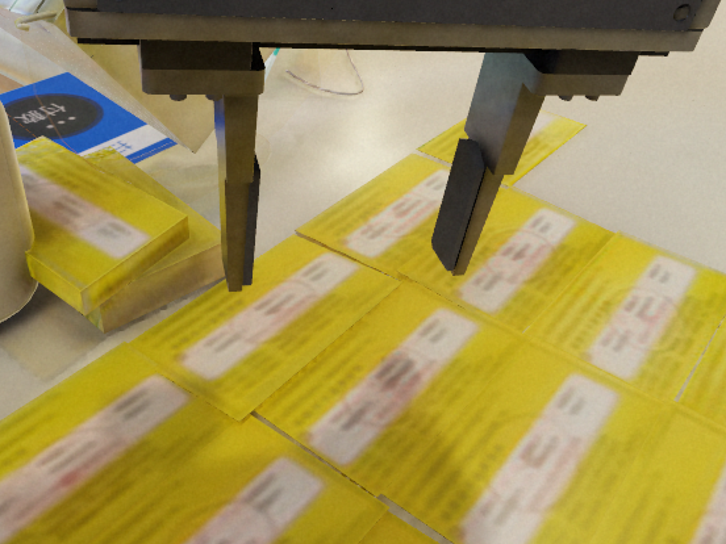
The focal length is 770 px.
### Check the photo: how much farther is point (x=271, y=310) than point (x=389, y=473)?
Around 5.5 centimeters deeper.

### Tell me how far into the scene the yellow coupon near (x=551, y=493) sits, measured from the camera.
Roughly 22.3 centimeters.

### How far off is point (x=516, y=507) from whoever took this picture?
Somewhere near 21.8 centimeters.

### Hey, which is nearer the camera, point (x=144, y=201) or point (x=314, y=415)?
Should be point (x=314, y=415).

### what depth is point (x=75, y=413) at
Approximately 23.5 centimeters.

### Distance of point (x=514, y=101) from the lens?
Point (x=514, y=101) sits about 20.5 centimeters away.

### How far does the yellow coupon near (x=551, y=493) sit from point (x=514, y=101)?
Straight line: 11.2 centimeters.

